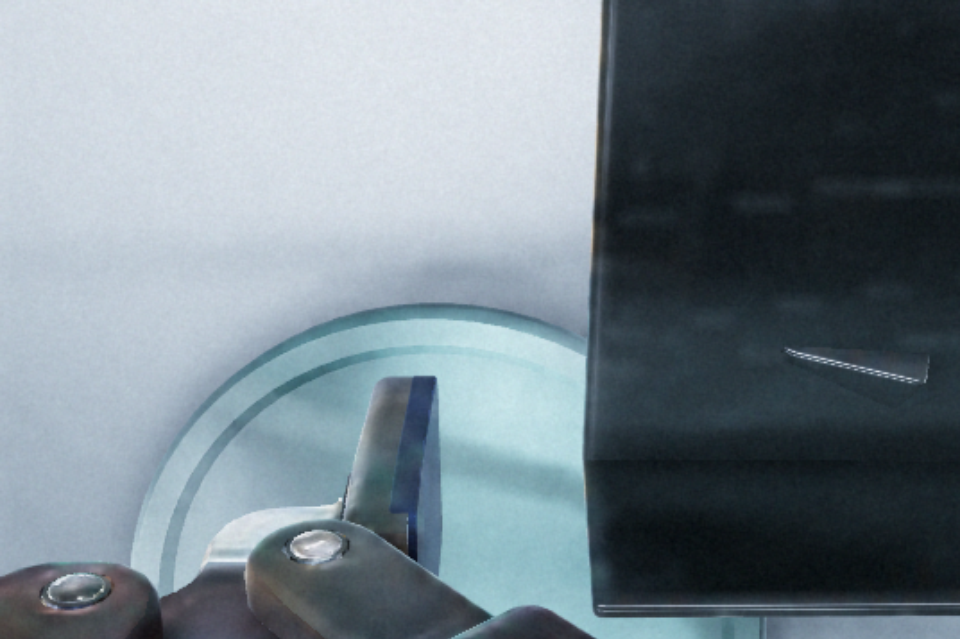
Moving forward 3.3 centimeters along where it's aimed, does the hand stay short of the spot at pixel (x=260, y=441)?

yep

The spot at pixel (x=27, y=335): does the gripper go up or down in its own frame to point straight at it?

To aim directly at the spot at pixel (x=27, y=335), the end effector must shift, in its own frame, down.

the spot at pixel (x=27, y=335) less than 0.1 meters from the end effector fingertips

nope

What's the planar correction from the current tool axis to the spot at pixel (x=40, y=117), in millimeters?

To center the spot at pixel (x=40, y=117) on the tool axis, the gripper moves 116 millimeters to the left and 20 millimeters up.

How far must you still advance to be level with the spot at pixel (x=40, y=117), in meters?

It's 0.078 meters.

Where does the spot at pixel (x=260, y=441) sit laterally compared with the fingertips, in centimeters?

8.0 centimeters to the left to line up with the spot at pixel (x=260, y=441).

